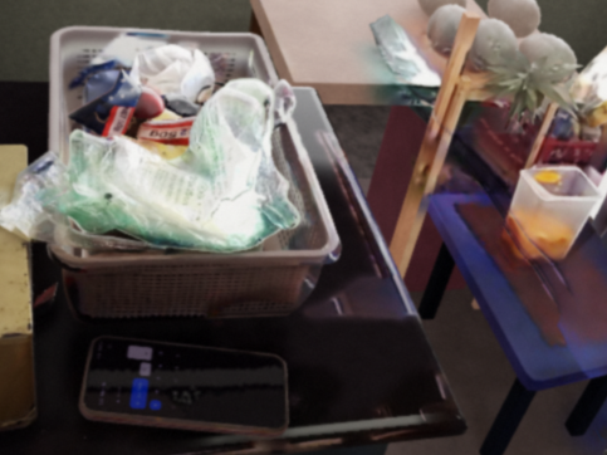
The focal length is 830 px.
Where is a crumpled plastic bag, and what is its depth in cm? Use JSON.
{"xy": [132, 196], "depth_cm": 64.8}
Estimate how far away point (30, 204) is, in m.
0.656
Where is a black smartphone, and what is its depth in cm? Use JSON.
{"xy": [123, 378], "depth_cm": 65.3}
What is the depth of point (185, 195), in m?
0.672
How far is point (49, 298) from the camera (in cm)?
70.8
